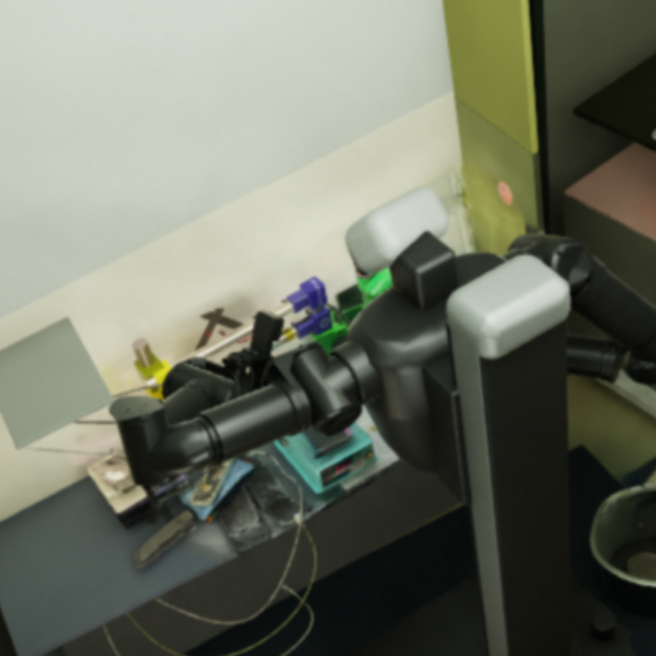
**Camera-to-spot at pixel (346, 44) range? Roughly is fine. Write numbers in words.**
seven feet

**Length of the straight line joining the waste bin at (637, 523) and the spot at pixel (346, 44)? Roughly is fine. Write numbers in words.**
five feet

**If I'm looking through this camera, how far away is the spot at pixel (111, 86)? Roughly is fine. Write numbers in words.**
seven feet

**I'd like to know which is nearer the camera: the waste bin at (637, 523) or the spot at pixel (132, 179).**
the spot at pixel (132, 179)

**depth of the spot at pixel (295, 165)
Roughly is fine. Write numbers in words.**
eight feet

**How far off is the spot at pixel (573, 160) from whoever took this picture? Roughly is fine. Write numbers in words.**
twelve feet

